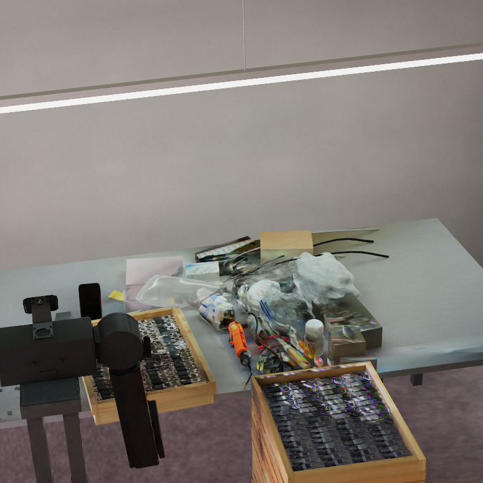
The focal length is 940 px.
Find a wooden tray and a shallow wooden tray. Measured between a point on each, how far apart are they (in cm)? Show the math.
Wooden tray: at (305, 413), depth ~ 283.8 cm
Shallow wooden tray: at (206, 374), depth ~ 297.9 cm
Difference in the image plane ~ 30.1 cm
Depth difference = 297.9 - 283.8 = 14.1 cm
Straight-line distance = sqrt(difference in the image plane**2 + depth difference**2) = sqrt(30.1**2 + 14.1**2) = 33.2 cm
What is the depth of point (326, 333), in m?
3.250
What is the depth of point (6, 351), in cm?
244.3
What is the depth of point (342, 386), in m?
2.939
